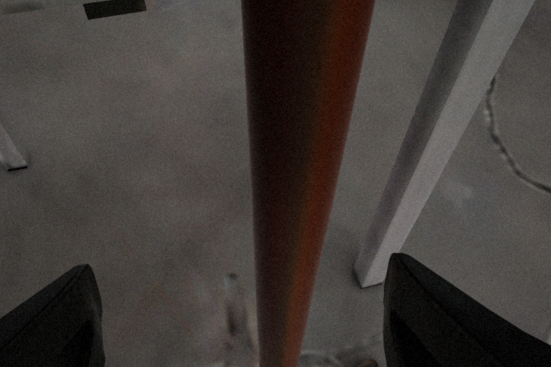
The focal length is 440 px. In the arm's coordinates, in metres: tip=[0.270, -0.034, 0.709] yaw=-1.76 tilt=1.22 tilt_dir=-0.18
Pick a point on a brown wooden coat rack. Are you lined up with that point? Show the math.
Brown wooden coat rack: at (315, 31)
Going straight down, the gripper lands: below the image
Gap right in the image: about 0.020 m
Gap up in the image: about 0.046 m
Image right, in the arm's axes = (cos(yaw), sin(yaw)) = (cos(-1.76), sin(-1.76)) = (-0.188, -0.982)
Image up, in the arm's axes = (-sin(yaw), cos(yaw)) = (0.982, -0.188)
Move = gap right * image right + gap up * image up = 0.020 * (-0.188, -0.982) + 0.046 * (0.982, -0.188) = (0.041, -0.028) m
Goal = tip + move = (0.270, -0.034) + (0.041, -0.028) = (0.311, -0.062) m
Length of the move = sqrt(0.041^2 + (-0.028)^2) = 0.050 m
Lined up (within 0.02 m)? 0.050 >= 0.02, so no
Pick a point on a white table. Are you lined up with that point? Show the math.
White table: at (462, 52)
Going straight down, the gripper lands: below the image
Gap right in the image: about 0.227 m
Gap up in the image: about 0.335 m
Image right, in the arm's axes = (cos(yaw), sin(yaw)) = (cos(-1.76), sin(-1.76)) = (-0.188, -0.982)
Image up, in the arm's axes = (-sin(yaw), cos(yaw)) = (0.982, -0.188)
Move = gap right * image right + gap up * image up = 0.227 * (-0.188, -0.982) + 0.335 * (0.982, -0.188) = (0.286, -0.286) m
Goal = tip + move = (0.270, -0.034) + (0.286, -0.286) = (0.556, -0.320) m
Length of the move = sqrt(0.286^2 + (-0.286)^2) = 0.404 m
Lined up (within 0.02 m)? 0.404 >= 0.02, so no
